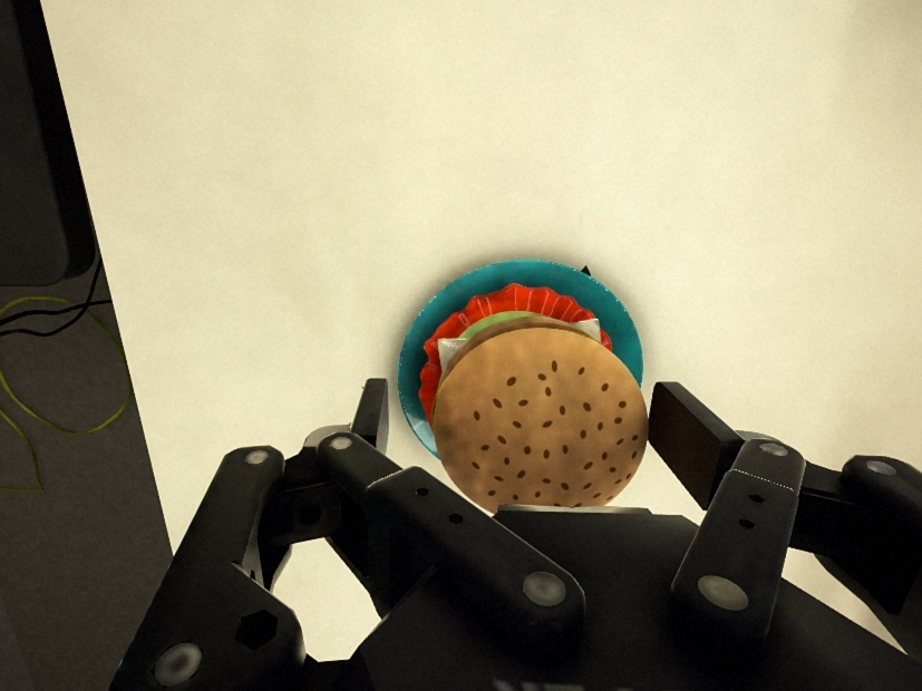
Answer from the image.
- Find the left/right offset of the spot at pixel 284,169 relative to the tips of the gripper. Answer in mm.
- Left by 84 mm
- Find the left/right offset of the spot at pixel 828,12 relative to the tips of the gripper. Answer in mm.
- Right by 101 mm
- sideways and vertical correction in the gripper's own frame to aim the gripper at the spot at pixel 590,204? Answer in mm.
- Right by 31 mm, up by 60 mm
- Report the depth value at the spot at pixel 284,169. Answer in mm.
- 182 mm
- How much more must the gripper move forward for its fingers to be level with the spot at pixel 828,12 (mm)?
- 34 mm
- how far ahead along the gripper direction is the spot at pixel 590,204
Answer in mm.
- 34 mm
